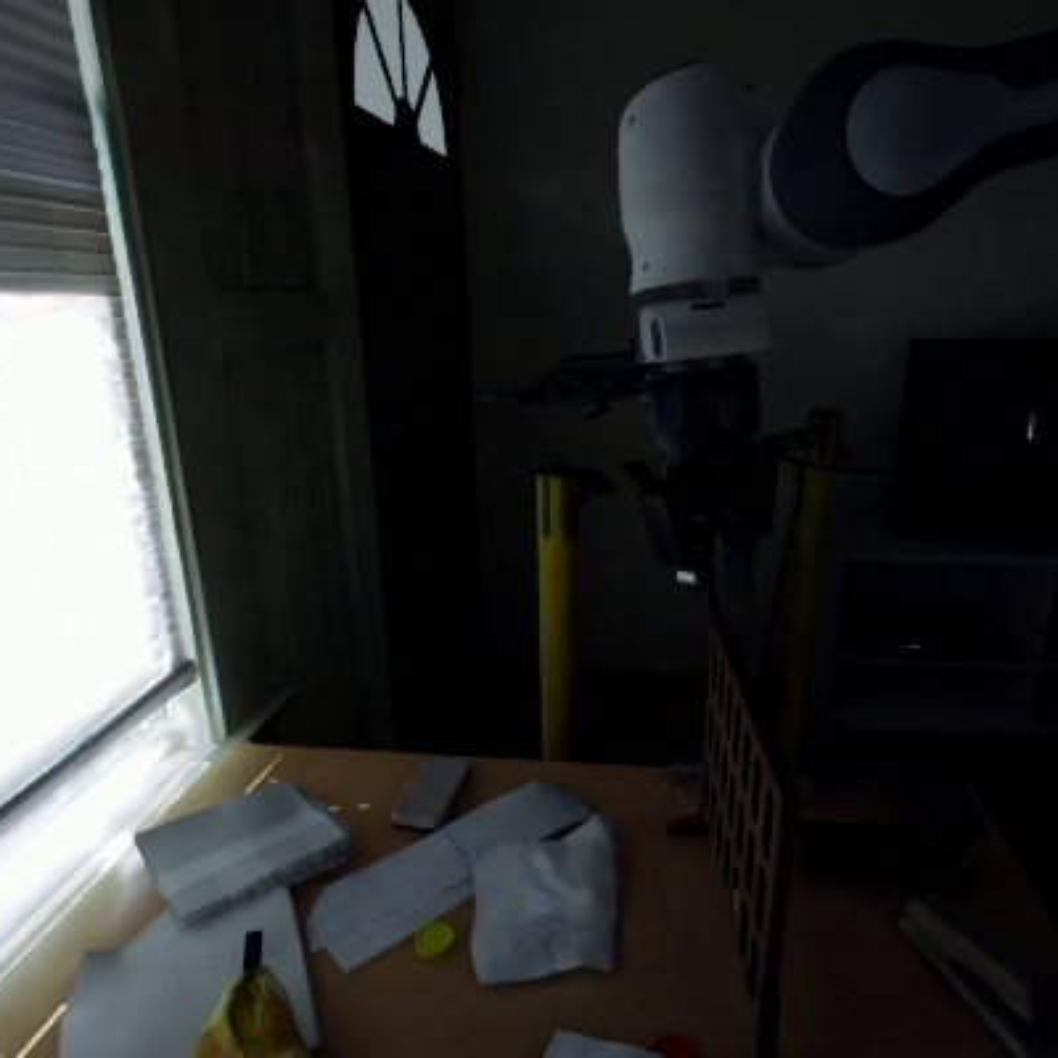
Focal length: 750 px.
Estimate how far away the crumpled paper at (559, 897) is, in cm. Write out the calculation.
Real size ~ 12.8 cm
Opposite edges: (476, 906), (616, 892)
Size in the image = sqrt((616 - 476)**2 + (906 - 892)**2) = 141 px
Depth = focal length * real size / size in the image = 750 * 12.8 / 141 = 68.1 cm
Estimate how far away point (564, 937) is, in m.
0.64
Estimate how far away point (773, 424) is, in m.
2.29
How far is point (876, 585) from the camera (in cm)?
231.5
